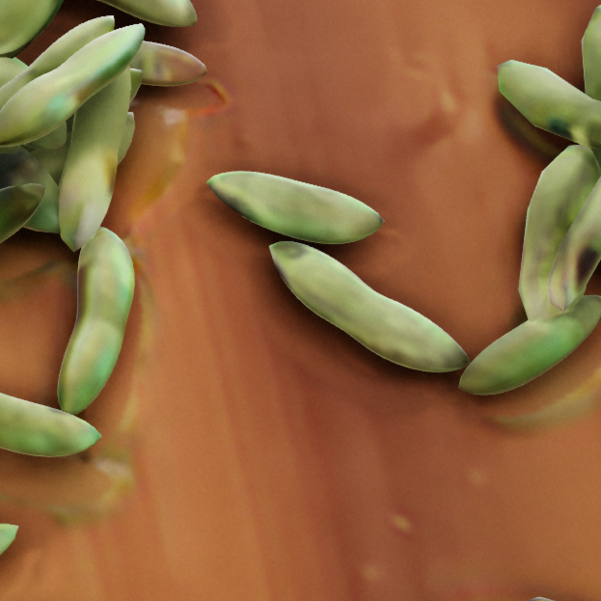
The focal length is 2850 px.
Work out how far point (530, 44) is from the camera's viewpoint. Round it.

About 55 cm.

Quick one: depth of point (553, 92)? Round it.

About 53 cm.

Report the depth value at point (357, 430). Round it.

About 51 cm.

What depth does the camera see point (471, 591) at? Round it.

About 50 cm.

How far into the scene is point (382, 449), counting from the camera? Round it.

About 51 cm.

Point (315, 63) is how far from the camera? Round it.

About 55 cm.

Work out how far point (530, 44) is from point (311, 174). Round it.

About 5 cm.

